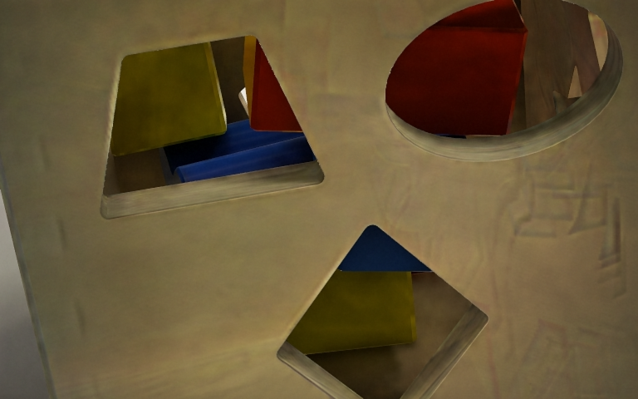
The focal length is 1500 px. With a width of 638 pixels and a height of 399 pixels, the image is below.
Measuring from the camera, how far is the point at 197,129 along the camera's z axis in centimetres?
38.6

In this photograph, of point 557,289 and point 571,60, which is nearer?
point 557,289

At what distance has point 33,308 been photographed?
297 mm

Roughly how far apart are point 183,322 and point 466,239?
0.059 m

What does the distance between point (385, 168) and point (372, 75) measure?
0.065 ft

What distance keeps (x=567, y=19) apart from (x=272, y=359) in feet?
0.387

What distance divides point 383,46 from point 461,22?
0.052 m

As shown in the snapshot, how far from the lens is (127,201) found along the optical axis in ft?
0.969

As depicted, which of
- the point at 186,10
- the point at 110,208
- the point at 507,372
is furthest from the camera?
the point at 507,372

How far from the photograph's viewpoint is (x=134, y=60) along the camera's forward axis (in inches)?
15.02

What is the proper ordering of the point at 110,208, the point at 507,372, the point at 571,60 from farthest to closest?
the point at 571,60 > the point at 507,372 > the point at 110,208

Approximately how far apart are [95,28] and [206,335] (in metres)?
0.069

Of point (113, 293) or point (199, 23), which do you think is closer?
point (199, 23)

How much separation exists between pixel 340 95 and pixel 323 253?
34mm

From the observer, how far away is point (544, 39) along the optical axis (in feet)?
1.296

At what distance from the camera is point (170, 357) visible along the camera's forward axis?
12.05 inches

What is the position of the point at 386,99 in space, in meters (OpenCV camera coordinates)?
(0.015, -0.022, 0.333)

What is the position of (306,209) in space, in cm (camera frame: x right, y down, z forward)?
(-0.3, 0.2, 29.4)

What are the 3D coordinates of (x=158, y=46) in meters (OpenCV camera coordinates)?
(-0.029, -0.028, 0.275)

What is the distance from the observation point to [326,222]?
29.6cm

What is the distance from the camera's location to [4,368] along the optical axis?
1.320ft

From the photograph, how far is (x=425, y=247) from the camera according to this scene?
0.301m

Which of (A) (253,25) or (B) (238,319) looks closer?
(A) (253,25)
